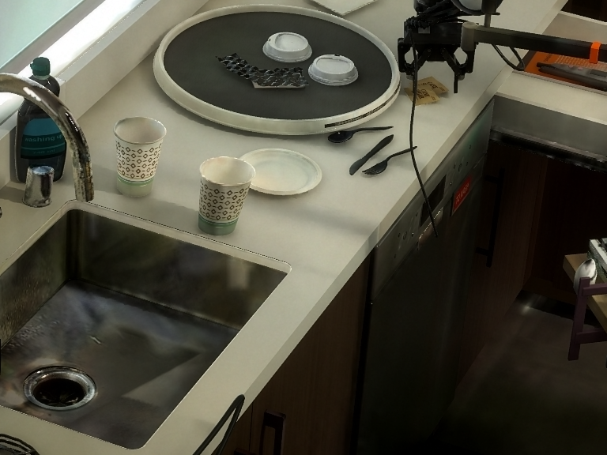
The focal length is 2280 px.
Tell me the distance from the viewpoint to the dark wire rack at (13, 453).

3.18 meters

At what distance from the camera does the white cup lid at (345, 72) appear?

4.17 meters

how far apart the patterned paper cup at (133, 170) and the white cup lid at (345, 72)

0.55 meters

